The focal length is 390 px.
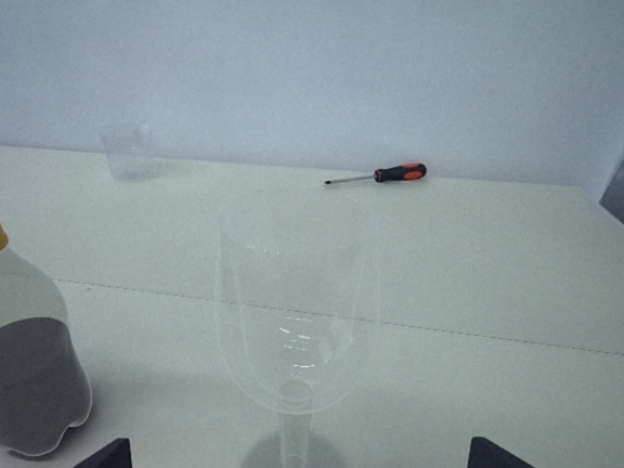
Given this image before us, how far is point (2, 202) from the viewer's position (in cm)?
53.9

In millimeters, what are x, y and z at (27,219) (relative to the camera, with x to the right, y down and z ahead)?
(-382, -20, 496)

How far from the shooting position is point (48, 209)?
523 mm

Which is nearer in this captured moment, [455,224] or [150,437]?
[150,437]

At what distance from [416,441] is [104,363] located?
23.7cm

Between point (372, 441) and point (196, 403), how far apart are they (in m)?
0.12

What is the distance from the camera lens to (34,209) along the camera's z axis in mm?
521

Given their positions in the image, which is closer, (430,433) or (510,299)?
(430,433)

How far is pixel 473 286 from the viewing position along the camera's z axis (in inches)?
15.98

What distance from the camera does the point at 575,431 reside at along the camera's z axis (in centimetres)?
26.7

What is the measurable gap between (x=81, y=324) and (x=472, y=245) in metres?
0.43

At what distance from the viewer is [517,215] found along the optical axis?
1.839ft

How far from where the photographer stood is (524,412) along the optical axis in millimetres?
278

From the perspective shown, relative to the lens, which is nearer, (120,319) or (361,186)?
(120,319)

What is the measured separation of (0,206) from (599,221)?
83.9 centimetres

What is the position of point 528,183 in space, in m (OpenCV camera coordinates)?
(0.362, -0.085, 0.671)

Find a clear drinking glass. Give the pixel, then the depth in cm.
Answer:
[130,144], 59.0 cm

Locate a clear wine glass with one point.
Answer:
[294, 247]

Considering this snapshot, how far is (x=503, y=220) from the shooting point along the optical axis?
0.54 m
